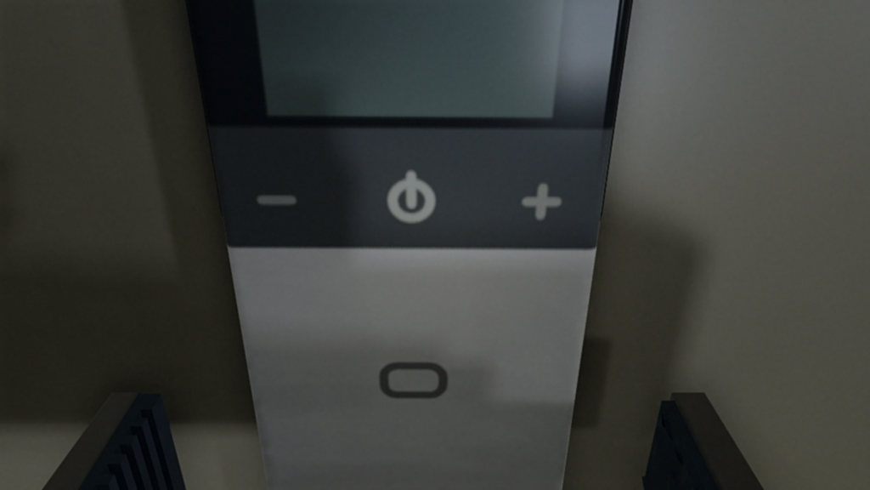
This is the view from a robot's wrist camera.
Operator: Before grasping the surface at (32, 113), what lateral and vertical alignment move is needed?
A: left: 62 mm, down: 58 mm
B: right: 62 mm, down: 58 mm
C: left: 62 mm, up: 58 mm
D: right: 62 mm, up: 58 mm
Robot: C
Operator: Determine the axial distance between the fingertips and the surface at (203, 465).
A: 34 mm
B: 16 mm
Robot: B
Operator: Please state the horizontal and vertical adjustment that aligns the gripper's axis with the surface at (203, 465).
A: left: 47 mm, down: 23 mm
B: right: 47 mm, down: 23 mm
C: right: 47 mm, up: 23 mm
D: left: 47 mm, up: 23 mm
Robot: A
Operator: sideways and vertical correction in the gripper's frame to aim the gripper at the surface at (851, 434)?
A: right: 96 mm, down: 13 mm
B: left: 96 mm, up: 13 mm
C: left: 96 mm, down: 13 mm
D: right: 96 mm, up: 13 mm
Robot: A
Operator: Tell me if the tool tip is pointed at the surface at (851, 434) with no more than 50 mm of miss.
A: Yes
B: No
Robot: B
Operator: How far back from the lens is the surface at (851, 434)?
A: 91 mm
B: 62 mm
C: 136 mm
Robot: C
